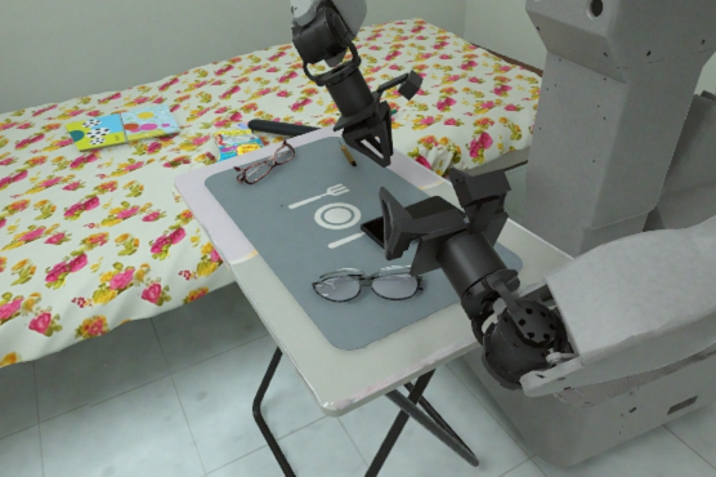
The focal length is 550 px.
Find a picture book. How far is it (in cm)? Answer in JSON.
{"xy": [150, 125], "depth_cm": 167.1}
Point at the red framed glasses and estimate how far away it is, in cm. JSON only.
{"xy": [256, 168], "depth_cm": 96.8}
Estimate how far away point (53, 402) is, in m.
1.320
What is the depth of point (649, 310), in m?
0.436
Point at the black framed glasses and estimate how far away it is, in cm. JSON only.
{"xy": [348, 285], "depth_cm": 71.0}
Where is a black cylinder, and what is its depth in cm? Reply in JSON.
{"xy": [265, 124], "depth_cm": 153.0}
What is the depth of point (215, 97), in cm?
182.9
